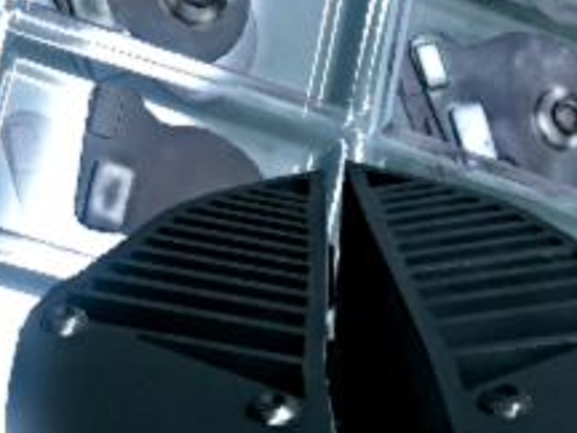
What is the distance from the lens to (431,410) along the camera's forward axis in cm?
14.1

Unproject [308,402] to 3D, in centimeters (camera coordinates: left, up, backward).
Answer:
(-0.1, -1.3, -13.6)

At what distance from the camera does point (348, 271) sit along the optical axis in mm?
182

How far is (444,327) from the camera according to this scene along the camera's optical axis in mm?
149

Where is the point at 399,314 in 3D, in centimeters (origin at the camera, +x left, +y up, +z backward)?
(-0.9, -0.8, -15.4)

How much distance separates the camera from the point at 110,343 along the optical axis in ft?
0.475

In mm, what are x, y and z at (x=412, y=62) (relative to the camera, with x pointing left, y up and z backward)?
(-15, 19, -245)

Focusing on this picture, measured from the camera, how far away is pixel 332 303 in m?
0.187

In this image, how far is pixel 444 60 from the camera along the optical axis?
0.807 feet

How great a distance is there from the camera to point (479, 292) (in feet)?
0.510

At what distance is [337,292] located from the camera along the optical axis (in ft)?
0.623

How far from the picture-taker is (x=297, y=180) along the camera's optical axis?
18.4cm
